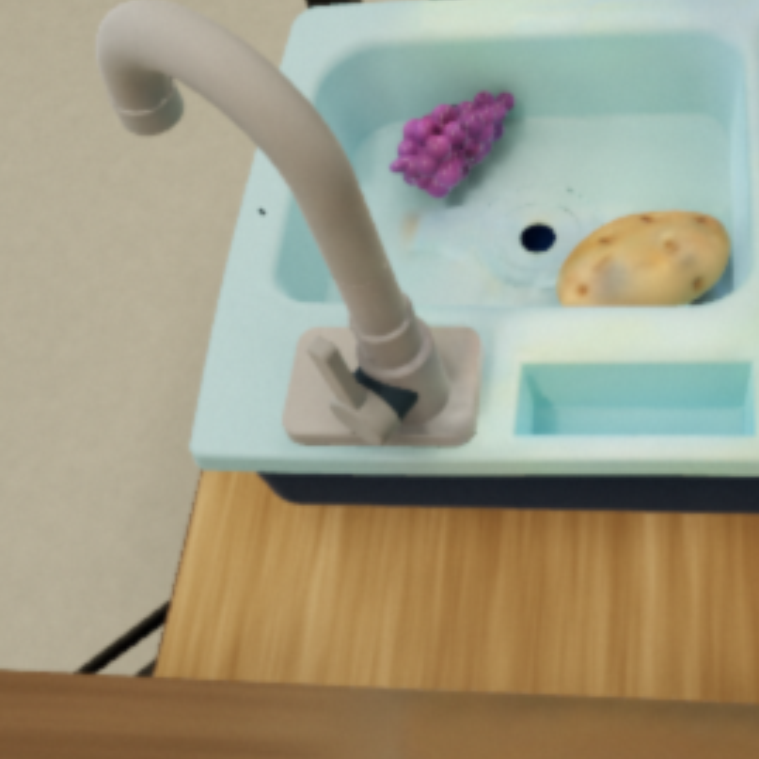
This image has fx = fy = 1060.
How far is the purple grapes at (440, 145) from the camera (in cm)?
55.2
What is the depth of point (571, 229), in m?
0.54
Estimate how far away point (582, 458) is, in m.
0.41
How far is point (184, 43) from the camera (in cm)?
27.8
